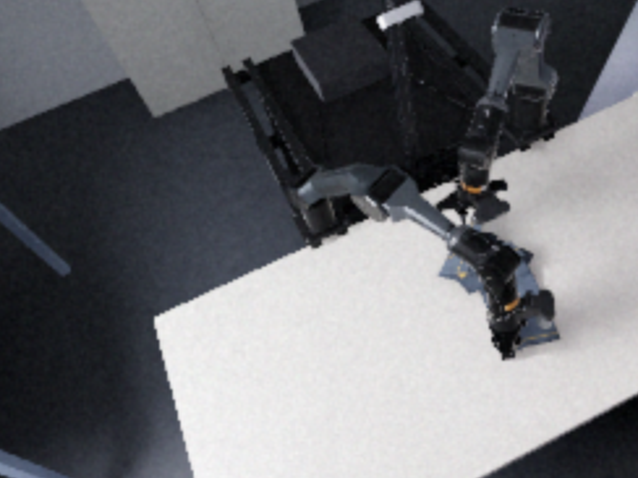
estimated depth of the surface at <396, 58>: 1.21 m
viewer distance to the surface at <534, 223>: 1.28 m
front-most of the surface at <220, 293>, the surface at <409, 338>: the surface at <409, 338>
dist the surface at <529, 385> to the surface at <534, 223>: 0.41 m
